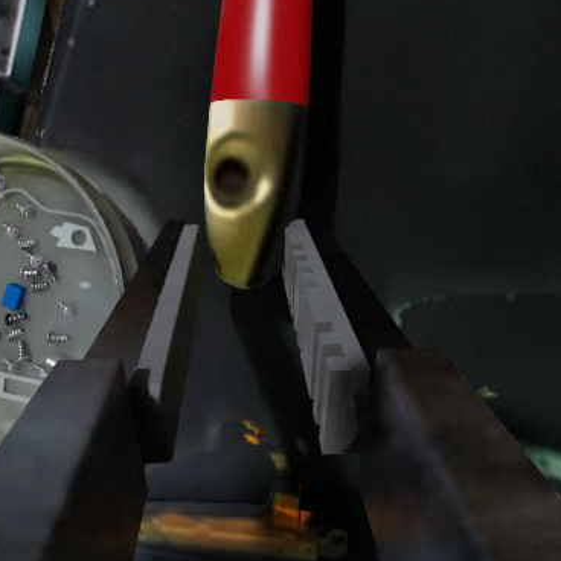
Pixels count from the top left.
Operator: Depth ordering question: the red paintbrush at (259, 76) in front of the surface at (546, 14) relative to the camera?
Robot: Yep
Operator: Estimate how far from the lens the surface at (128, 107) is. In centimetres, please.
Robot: Roughly 10.2 cm
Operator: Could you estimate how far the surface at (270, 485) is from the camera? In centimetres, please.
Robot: Roughly 11.5 cm
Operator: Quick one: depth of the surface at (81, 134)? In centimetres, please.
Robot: Roughly 10.4 cm
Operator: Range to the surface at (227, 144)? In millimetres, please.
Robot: Roughly 70 mm
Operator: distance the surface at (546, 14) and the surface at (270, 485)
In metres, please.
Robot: Roughly 0.141 m
